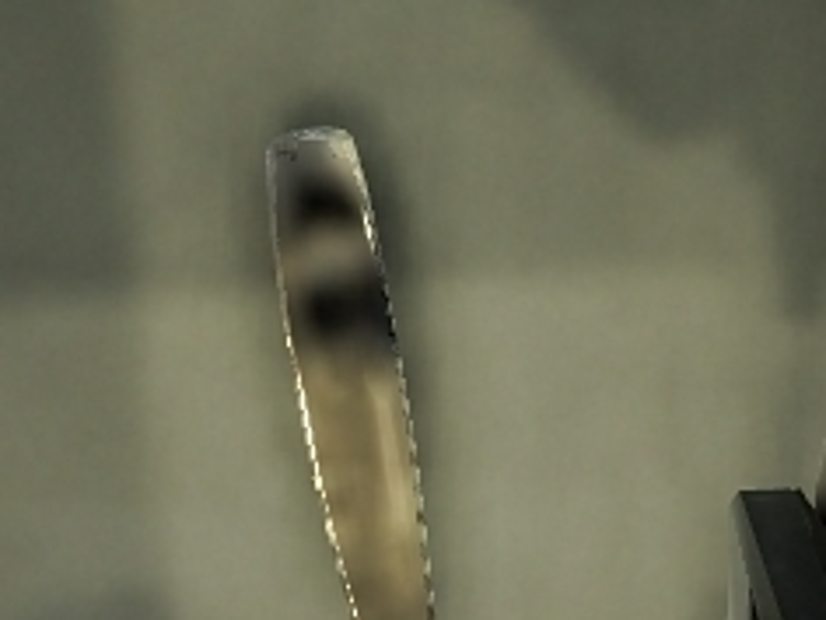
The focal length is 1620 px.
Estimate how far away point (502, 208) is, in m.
0.19
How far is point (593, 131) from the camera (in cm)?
19.3
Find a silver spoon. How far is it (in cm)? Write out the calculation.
Location: (330, 313)
Opposite edges: (308, 445), (412, 426)
Apparent size = √((412 − 308)² + (445 − 426)²) = 106 px
True size ≈ 1.2 cm
Distance from the camera = focal length × true size / apparent size = 1620 × 1.2 / 106 = 18.3 cm
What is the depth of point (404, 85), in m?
0.19
